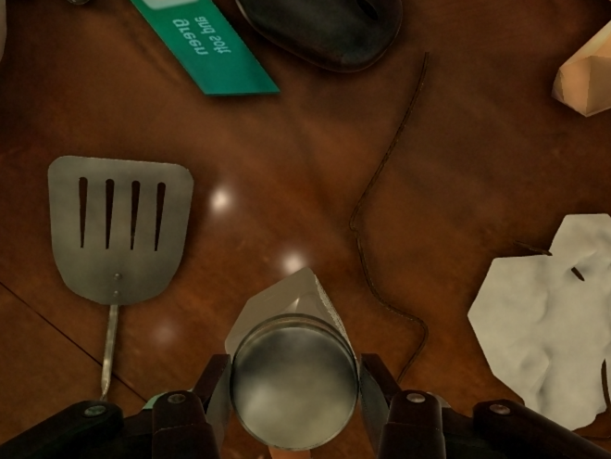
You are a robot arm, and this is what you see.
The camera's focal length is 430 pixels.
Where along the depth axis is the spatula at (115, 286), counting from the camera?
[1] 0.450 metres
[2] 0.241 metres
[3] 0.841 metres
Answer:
[2] 0.241 metres
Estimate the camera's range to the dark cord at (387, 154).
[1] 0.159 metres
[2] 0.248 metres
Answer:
[2] 0.248 metres
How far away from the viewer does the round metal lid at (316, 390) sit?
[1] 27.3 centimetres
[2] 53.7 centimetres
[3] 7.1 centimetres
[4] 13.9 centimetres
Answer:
[4] 13.9 centimetres
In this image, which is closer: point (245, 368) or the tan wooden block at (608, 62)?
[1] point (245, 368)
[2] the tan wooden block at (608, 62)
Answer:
[1] point (245, 368)
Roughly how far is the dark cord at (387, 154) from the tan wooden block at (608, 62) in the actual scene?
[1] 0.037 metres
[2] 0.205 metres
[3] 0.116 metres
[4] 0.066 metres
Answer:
[3] 0.116 metres
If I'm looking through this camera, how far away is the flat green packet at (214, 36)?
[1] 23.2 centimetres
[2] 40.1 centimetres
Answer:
[1] 23.2 centimetres
